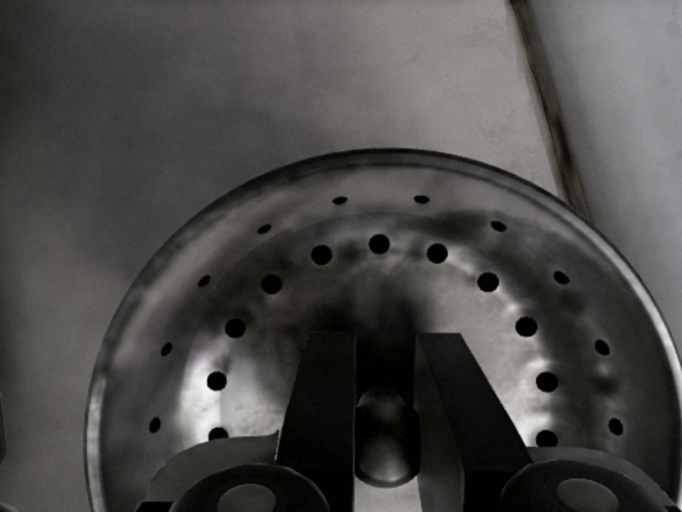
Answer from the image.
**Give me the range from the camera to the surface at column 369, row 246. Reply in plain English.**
The depth at the surface at column 369, row 246 is 8.6 centimetres.

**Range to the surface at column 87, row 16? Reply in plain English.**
Seen from the camera, the surface at column 87, row 16 lies at a depth of 14.0 centimetres.

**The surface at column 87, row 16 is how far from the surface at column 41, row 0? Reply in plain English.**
The 3D distance between the surface at column 41, row 0 and the surface at column 87, row 16 comes to 1.3 centimetres.

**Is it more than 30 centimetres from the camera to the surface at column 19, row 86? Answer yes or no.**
No.

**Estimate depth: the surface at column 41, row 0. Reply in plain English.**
The estimated depth of the surface at column 41, row 0 from the camera is 14.1 centimetres.

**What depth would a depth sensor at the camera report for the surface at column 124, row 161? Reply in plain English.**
From the viewpoint of this photo, the surface at column 124, row 161 is 14.0 centimetres away.

